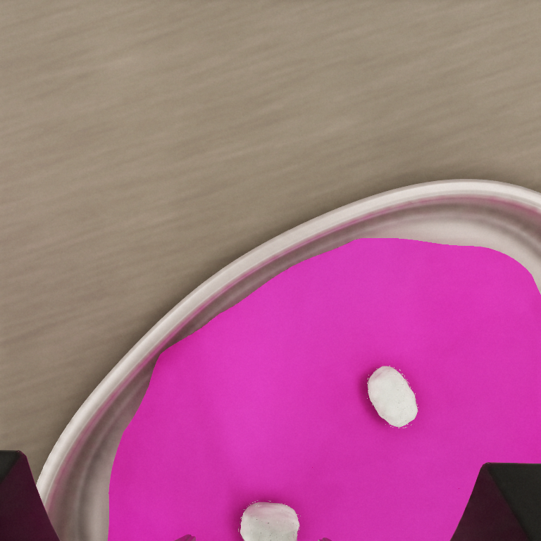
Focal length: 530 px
### Please give distance of the point at 44,313 from the point at 261,532. Report lengths in centimeters.
9.6

### i need the depth for the point at 191,206
Report lengths in centimeters.
17.0

### Is the point at 44,313 less than 9.1 centimetres away from where the picture was taken? Return a boolean.
False

### How far off is the point at 191,206 from the point at 11,103? Report lengths in centimeters.
6.5

### Estimate how far the point at 385,177 lies from the point at 60,97 in the physical scene. Report lengths in centimeters.
10.7

### Is the separation between the point at 60,97 and the camera under 40 centimetres? Return a boolean.
True

